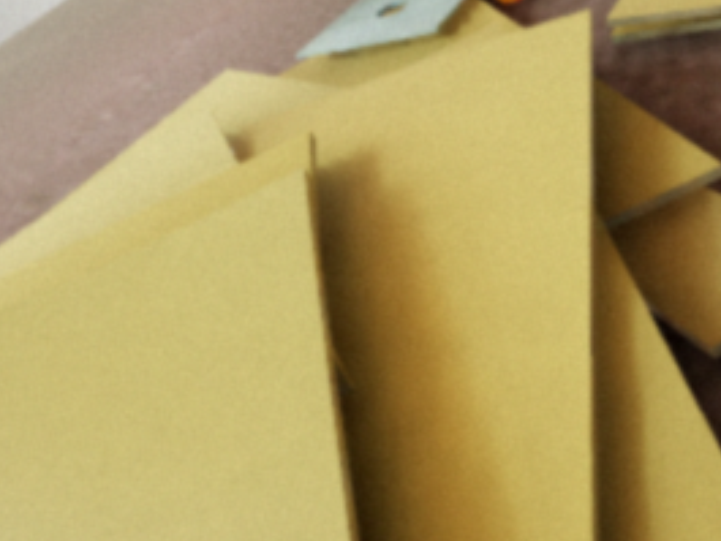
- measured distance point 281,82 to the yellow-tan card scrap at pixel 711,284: 4 in
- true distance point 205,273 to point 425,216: 1 in
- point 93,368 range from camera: 3 in
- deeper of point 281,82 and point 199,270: point 281,82
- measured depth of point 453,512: 2 in
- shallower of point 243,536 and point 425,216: point 243,536
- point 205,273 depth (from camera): 3 in
